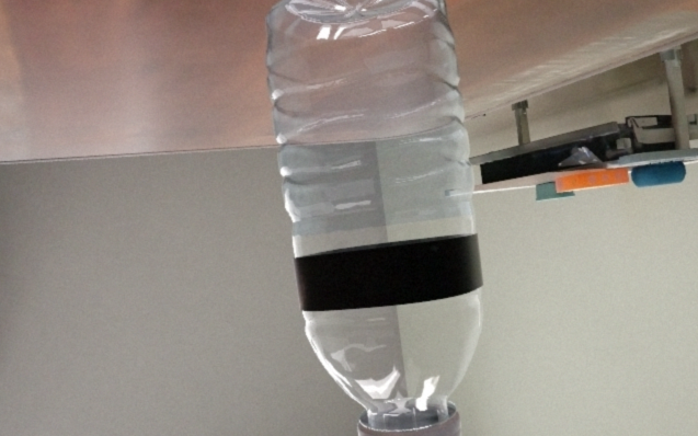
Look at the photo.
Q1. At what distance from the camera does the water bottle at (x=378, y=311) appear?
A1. 18.1cm

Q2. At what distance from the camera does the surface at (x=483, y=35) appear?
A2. 27.5cm

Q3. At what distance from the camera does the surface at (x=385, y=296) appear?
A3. 18.0cm

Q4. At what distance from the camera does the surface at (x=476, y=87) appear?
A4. 38.5cm

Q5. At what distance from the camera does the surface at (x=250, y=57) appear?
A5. 26.4cm

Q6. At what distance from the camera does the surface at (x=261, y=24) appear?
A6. 22.6cm

